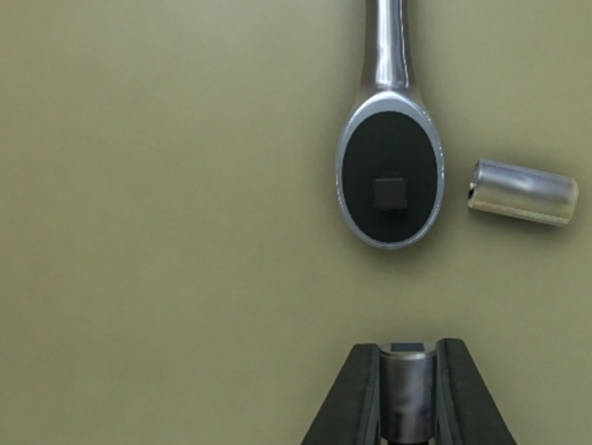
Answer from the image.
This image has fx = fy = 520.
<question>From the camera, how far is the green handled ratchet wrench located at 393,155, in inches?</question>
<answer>Maybe 4.3 inches.</answer>
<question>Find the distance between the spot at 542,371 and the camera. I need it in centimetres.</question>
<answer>It's about 11.7 centimetres away.</answer>
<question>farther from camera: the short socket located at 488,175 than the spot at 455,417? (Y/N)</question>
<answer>Y</answer>
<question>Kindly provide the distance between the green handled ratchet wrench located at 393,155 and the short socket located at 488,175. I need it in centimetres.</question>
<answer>That's roughly 2.2 centimetres.</answer>
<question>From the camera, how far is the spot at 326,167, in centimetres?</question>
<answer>Its depth is about 12.7 centimetres.</answer>
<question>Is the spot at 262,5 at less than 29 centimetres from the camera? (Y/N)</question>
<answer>Y</answer>
